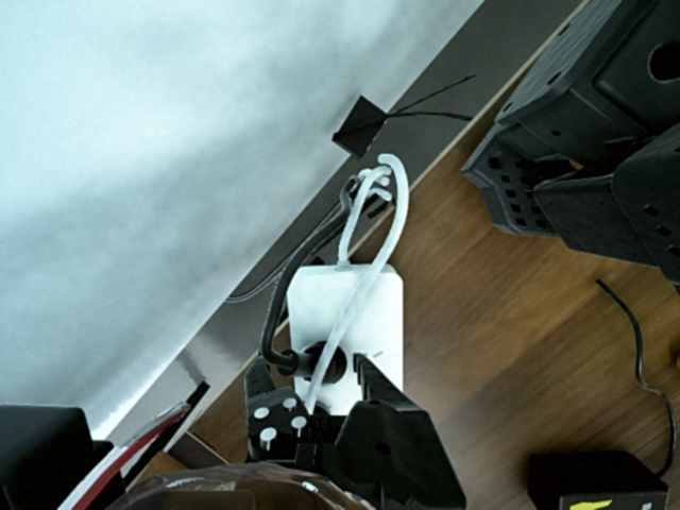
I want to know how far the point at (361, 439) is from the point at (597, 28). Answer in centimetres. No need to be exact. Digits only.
15
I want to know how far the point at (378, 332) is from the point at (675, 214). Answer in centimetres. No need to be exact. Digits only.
14
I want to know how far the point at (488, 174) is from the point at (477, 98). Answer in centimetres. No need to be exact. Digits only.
92
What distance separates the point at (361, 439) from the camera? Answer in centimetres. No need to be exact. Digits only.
8
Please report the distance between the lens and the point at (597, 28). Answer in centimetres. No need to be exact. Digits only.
9
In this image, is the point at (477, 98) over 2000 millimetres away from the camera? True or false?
false
